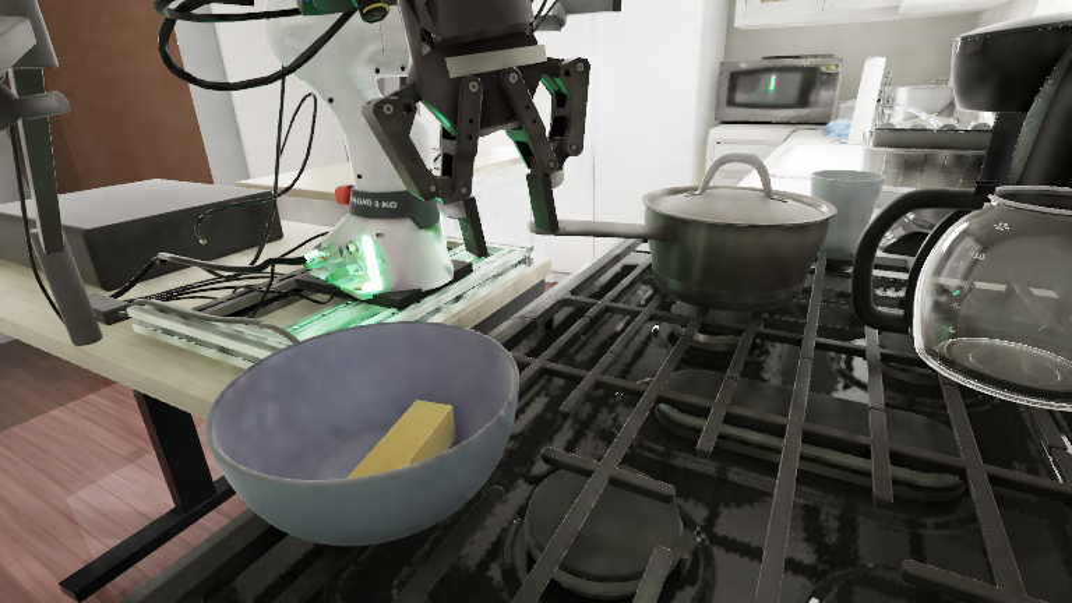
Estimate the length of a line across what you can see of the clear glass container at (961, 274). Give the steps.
Actual span: about 14.8 cm
Opposite edges: (961, 188), (961, 383)
Span in pixels = 383 - 188 = 195 px
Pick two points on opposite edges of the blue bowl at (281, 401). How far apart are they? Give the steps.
Actual span: about 14.4 cm
Opposite edges: (222, 470), (517, 396)
Span in pixels = sqrt((517 - 222)^2 + (470 - 396)^2) = 304 px
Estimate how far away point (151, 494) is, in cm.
169.5
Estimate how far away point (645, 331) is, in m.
0.671
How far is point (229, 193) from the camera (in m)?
1.144
